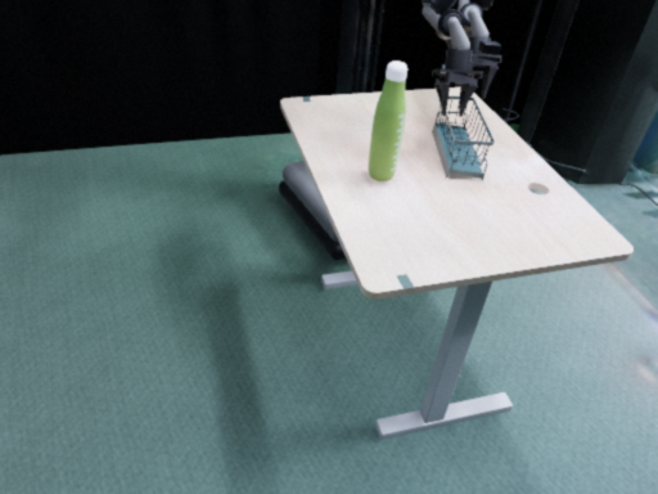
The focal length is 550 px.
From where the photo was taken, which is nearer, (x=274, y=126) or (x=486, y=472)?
(x=486, y=472)

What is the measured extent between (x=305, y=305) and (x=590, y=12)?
169.8 cm

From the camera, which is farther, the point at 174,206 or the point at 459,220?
the point at 174,206

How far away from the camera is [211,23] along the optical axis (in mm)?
2394

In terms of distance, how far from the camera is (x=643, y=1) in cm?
210.3

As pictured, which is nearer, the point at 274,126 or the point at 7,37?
the point at 7,37

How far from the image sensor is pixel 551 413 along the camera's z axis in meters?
1.641

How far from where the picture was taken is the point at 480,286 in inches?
47.83

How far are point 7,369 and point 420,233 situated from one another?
4.269 feet

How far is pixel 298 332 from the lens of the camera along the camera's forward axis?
1.816 metres

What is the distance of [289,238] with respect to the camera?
7.141ft

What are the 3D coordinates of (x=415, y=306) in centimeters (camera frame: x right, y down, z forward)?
(30.4, 20.9, 193.9)

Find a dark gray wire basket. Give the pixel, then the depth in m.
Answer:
(462, 155), 1.372 m

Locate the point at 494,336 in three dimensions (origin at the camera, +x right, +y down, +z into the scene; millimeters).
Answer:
(554, 300, 1857)

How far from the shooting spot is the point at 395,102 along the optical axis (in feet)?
3.807

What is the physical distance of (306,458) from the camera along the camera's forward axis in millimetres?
1485

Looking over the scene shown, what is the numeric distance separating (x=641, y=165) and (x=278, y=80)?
5.975 feet

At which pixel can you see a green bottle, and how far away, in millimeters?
(379,166), 1254 millimeters

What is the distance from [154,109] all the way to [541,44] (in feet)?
6.260
